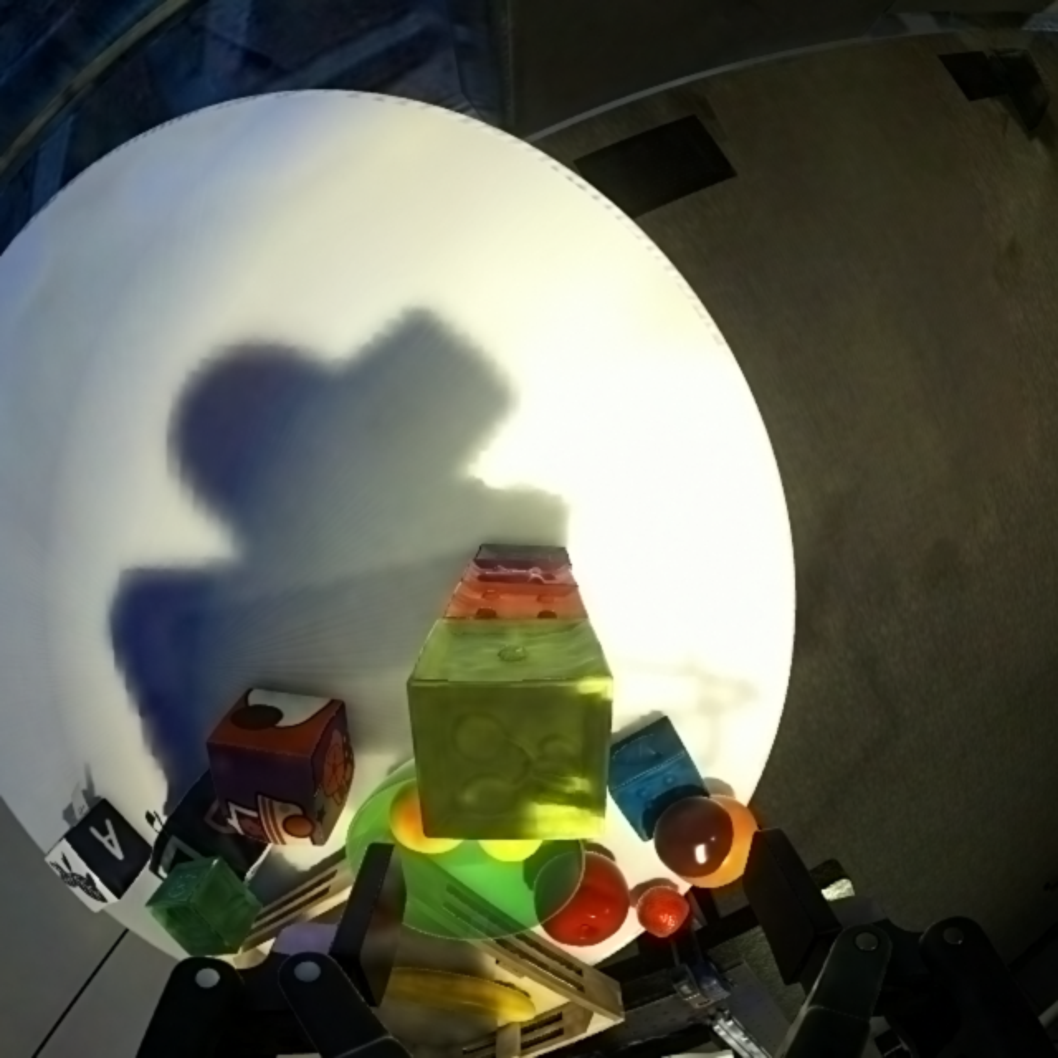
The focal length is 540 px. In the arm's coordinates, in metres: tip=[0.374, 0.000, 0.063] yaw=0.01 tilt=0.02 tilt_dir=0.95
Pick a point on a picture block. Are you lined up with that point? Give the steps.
Picture block: pixel (278, 772)
Going straight down, the gripper lands at: (570, 797)
Error right in the picture: about -0.160 m
Error up in the picture: about -0.087 m, ignoring height (the point only appears above the landing spot because of the viewpoint)
Picture right, in the arm's axes = (cos(yaw), sin(yaw)) = (cos(0.01), sin(0.01)) = (1.000, 0.010)
Picture up, in the arm's axes = (-sin(yaw), cos(yaw)) = (-0.010, 1.000)
Move = error right * picture right + error up * picture up = -0.160 * (1.000, 0.010) + (-0.087) * (-0.010, 1.000) = (-0.159, -0.089) m
Goal = tip + move = (0.374, 0.000) + (-0.159, -0.089) = (0.215, -0.089) m
Length of the move = sqrt((-0.159)^2 + (-0.089)^2) = 0.182 m
Lined up (within 0.02 m)? 0.182 >= 0.02, so no
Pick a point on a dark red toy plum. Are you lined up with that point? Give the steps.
Dark red toy plum: pixel (696, 822)
Going straight down, the gripper lands at: (570, 797)
Error right in the picture: about 0.091 m
Error up in the picture: about -0.118 m
Picture right, in the arm's axes = (cos(yaw), sin(yaw)) = (cos(0.01), sin(0.01)) = (1.000, 0.010)
Picture up, in the arm's axes = (-sin(yaw), cos(yaw)) = (-0.010, 1.000)
Move = error right * picture right + error up * picture up = 0.091 * (1.000, 0.010) + (-0.118) * (-0.010, 1.000) = (0.092, -0.117) m
Goal = tip + move = (0.374, 0.000) + (0.092, -0.117) = (0.466, -0.117) m
Length of the move = sqrt(0.092^2 + (-0.117)^2) = 0.149 m
Lined up (within 0.02 m)? 0.149 >= 0.02, so no
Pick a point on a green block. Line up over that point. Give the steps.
Green block: pixel (190, 910)
Going straight down, the gripper lands at: (570, 797)
Error right in the picture: about -0.234 m
Error up in the picture: about -0.188 m
Picture right, in the arm's axes = (cos(yaw), sin(yaw)) = (cos(0.01), sin(0.01)) = (1.000, 0.010)
Picture up, in the arm's axes = (-sin(yaw), cos(yaw)) = (-0.010, 1.000)
Move = error right * picture right + error up * picture up = -0.234 * (1.000, 0.010) + (-0.188) * (-0.010, 1.000) = (-0.232, -0.190) m
Goal = tip + move = (0.374, 0.000) + (-0.232, -0.190) = (0.142, -0.190) m
Length of the move = sqrt((-0.232)^2 + (-0.190)^2) = 0.300 m
Already lined up (within 0.02 m)? 0.300 >= 0.02, so no
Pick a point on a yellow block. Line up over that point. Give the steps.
Yellow block: pixel (483, 713)
Going straight down, the gripper lands at: (570, 797)
Error right in the picture: about -0.024 m
Error up in the picture: about 0.029 m
Picture right, in the arm's axes = (cos(yaw), sin(yaw)) = (cos(0.01), sin(0.01)) = (1.000, 0.010)
Picture up, in the arm's axes = (-sin(yaw), cos(yaw)) = (-0.010, 1.000)
Move = error right * picture right + error up * picture up = -0.024 * (1.000, 0.010) + 0.029 * (-0.010, 1.000) = (-0.024, 0.029) m
Goal = tip + move = (0.374, 0.000) + (-0.024, 0.029) = (0.350, 0.029) m
Length of the move = sqrt((-0.024)^2 + 0.029^2) = 0.038 m
Already lined up (within 0.02 m)? 0.038 >= 0.02, so no
